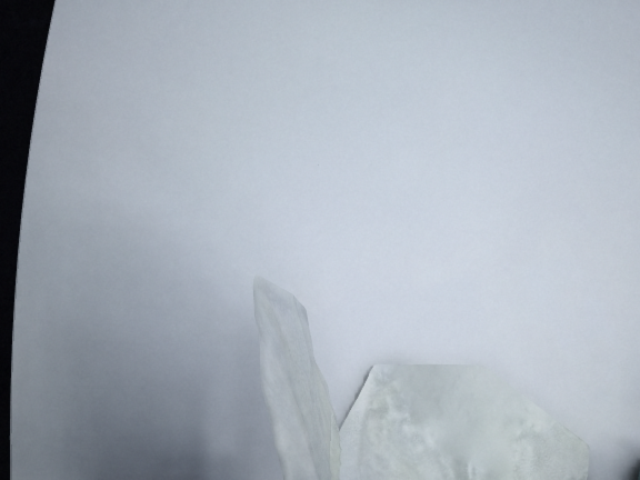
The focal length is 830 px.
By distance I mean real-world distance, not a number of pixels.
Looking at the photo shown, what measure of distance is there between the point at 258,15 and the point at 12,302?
0.820 m

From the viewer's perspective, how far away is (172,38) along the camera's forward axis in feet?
1.285

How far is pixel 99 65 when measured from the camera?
15.35 inches

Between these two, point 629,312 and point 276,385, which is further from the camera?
point 629,312

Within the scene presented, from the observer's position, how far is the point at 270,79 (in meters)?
0.387

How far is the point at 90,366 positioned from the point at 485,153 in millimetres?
199

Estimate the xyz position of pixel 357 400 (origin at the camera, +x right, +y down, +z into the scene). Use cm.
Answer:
(1.6, 6.9, 35.4)

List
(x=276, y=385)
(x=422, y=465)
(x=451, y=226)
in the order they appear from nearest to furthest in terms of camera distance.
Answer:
(x=276, y=385) < (x=422, y=465) < (x=451, y=226)

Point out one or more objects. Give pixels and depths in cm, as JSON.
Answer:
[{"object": "white napkin", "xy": [290, 352], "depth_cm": 18.7}]

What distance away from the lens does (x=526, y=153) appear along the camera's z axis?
37.7 centimetres

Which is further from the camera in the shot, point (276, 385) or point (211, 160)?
point (211, 160)

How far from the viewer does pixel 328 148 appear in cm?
38.0

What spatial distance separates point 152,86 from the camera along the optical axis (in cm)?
38.7

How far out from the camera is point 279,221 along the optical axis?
1.227ft

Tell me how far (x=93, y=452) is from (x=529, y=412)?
0.187 m

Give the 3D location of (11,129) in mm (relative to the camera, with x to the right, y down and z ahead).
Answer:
(-419, -150, 1144)

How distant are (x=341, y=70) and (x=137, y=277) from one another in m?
0.133

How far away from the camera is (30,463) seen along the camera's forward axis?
0.357 meters
